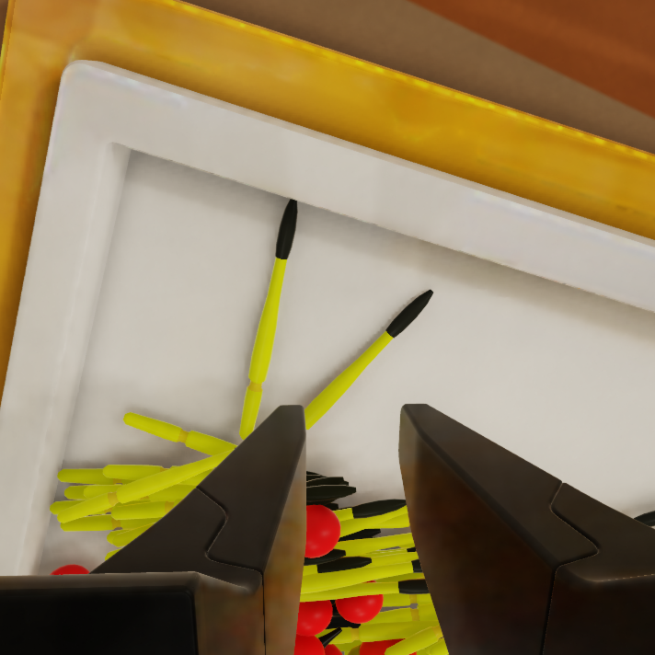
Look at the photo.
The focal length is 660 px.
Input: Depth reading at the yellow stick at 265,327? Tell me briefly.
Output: It's 14.8 cm away.
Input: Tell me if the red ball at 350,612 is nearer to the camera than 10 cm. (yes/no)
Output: No.
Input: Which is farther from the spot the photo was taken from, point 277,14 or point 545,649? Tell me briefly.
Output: I'd go with point 277,14.
